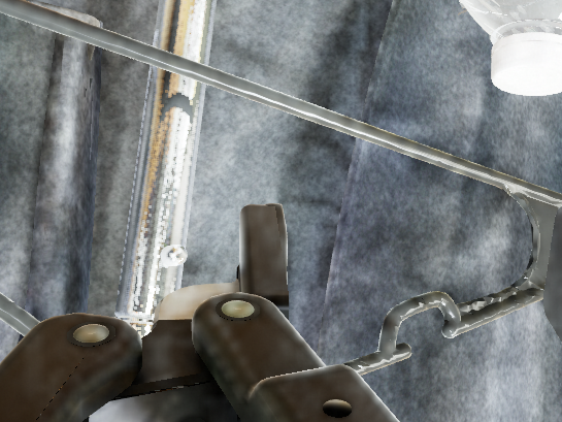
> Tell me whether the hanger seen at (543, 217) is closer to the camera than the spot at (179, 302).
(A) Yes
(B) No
(B)
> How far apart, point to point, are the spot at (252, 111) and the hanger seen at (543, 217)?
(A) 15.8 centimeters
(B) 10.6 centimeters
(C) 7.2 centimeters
(A)
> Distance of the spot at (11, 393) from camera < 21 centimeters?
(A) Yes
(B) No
(A)
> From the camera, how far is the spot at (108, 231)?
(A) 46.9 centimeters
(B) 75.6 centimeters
(A)
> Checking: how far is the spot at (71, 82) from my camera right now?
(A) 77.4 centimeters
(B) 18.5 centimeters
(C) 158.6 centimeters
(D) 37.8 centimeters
(D)
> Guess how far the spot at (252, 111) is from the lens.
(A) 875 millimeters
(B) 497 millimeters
(B)
